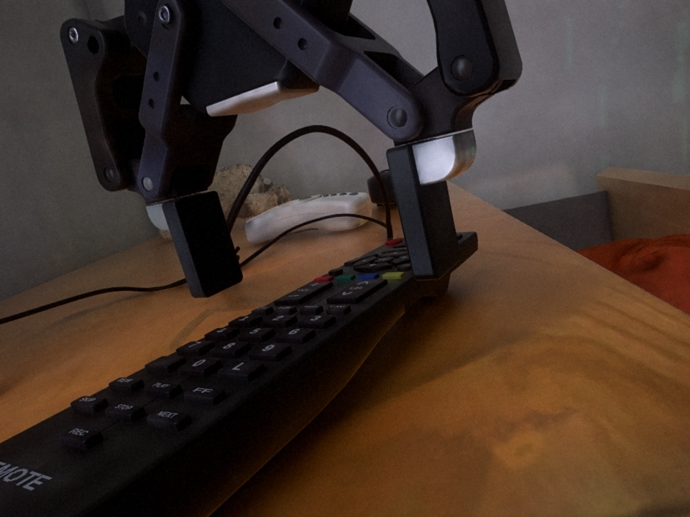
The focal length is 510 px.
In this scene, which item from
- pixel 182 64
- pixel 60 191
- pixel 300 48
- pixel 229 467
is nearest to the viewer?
pixel 229 467

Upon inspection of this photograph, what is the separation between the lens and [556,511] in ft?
0.314

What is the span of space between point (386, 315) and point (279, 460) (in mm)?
57

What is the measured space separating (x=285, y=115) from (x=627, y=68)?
59.1 cm

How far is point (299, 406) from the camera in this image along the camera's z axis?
130mm

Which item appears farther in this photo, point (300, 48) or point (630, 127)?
point (630, 127)

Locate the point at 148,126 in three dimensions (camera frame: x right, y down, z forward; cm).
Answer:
(-6.3, -4.3, 17.0)

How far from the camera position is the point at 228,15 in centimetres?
14.7

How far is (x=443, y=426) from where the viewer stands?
5.21 inches

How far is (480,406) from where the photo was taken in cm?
13.8

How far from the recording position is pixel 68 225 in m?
0.716

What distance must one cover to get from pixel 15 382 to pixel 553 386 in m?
0.248

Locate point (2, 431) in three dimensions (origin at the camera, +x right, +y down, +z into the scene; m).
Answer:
(-0.128, 0.065, 0.199)

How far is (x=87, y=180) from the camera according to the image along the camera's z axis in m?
0.786

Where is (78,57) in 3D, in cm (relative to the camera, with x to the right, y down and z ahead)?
(-9.1, -6.9, 18.2)

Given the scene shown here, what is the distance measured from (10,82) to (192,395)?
2.322 feet

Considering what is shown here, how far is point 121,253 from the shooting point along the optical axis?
0.748m

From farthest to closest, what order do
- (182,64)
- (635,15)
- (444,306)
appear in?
(635,15) → (444,306) → (182,64)

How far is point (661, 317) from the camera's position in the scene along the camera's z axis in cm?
16.4

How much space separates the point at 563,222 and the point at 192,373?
80.0cm

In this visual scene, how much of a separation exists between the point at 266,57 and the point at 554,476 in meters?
0.127

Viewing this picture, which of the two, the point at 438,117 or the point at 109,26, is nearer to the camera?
the point at 438,117

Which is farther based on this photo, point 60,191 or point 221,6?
point 60,191
